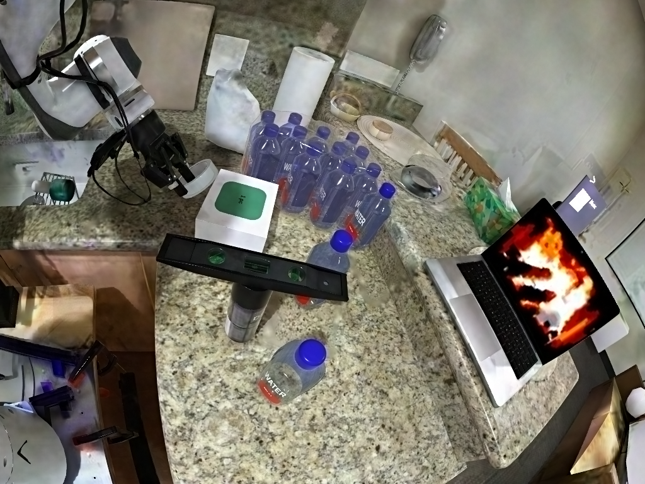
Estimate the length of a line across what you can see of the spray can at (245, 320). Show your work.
Actual span ≈ 4.7 cm
Opposite edges: (226, 315), (258, 324)
Span in pixels = √((258 − 226)² + (324 − 315)²) = 33 px
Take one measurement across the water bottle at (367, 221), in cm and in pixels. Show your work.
Actual span ≈ 6.4 cm
Opposite edges: (354, 213), (379, 229)
Span in pixels = √((379 − 354)² + (229 − 213)²) = 30 px
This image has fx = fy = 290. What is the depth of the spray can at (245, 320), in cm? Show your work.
Distance = focal length × actual span ÷ span in pixels = 290 × 4.7 ÷ 33 = 41.3 cm
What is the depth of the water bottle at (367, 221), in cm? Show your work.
Distance = focal length × actual span ÷ span in pixels = 290 × 6.4 ÷ 30 = 61.9 cm
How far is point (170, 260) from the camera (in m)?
0.279
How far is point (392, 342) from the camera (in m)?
0.537
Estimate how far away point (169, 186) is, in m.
0.485
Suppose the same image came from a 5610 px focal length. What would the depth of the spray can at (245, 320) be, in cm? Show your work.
Distance = focal length × actual span ÷ span in pixels = 5610 × 4.7 ÷ 33 = 799.0 cm
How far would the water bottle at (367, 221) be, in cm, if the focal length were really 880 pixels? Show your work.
Distance = focal length × actual span ÷ span in pixels = 880 × 6.4 ÷ 30 = 187.7 cm
